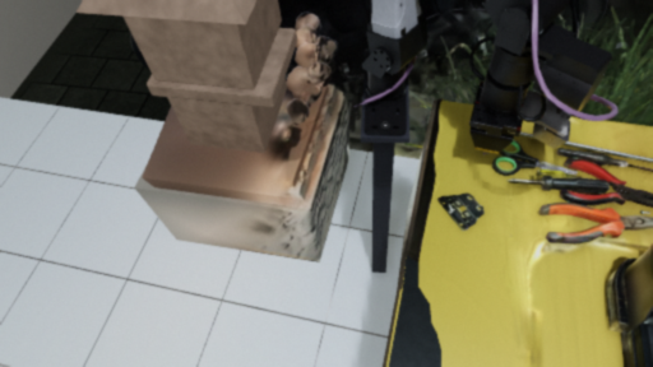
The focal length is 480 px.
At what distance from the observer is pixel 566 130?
642 mm

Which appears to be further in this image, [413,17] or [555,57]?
[413,17]

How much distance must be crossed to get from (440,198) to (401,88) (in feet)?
0.677

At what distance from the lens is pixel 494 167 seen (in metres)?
0.742

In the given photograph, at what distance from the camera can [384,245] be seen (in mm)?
1280

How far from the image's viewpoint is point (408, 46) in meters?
0.705

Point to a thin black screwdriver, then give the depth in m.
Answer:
(584, 156), 0.730 m

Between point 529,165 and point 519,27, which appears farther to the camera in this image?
point 529,165

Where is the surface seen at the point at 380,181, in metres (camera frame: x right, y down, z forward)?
(0.118, -0.004, 1.033)

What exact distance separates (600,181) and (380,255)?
2.343 feet

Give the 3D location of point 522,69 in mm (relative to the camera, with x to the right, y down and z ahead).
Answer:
(238, -139, 580)

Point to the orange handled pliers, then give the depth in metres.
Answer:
[608,224], 0.664 metres

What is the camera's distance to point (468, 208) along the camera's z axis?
70.8 cm

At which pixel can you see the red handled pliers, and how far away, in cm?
[630, 193], 69.5 cm

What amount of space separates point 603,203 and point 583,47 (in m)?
0.265

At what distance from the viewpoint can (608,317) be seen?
60.3 centimetres

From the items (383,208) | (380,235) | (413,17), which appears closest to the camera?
(413,17)

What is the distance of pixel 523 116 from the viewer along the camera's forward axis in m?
0.619

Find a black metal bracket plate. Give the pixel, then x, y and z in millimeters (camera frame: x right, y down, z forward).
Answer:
(449, 200), at (185, 26, 717)

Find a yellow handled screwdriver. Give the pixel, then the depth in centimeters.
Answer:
[541,172], 71.9 centimeters

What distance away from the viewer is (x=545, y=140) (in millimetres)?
657

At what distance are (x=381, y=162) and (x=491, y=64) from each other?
0.395 metres
